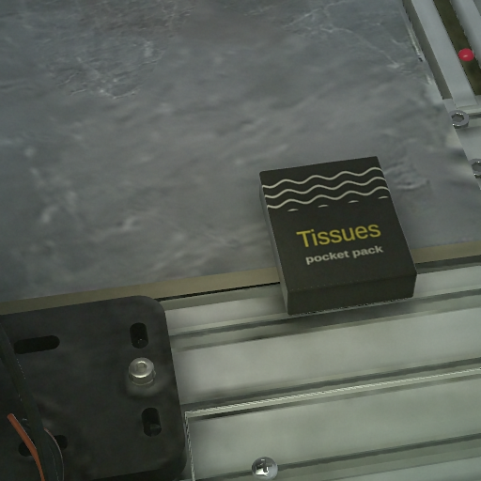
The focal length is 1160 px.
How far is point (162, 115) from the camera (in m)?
0.491
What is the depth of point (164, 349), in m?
0.394
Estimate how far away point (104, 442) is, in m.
0.371
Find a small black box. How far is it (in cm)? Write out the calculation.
Position in the image: (336, 266)
Edges: (270, 244), (400, 224)
Size in pixels = √((400 − 270)² + (244 − 224)²) = 132 px
Real size ≈ 4.8 cm
Distance = focal length × real size ÷ size in pixels = 1160 × 4.8 ÷ 132 = 42.2 cm
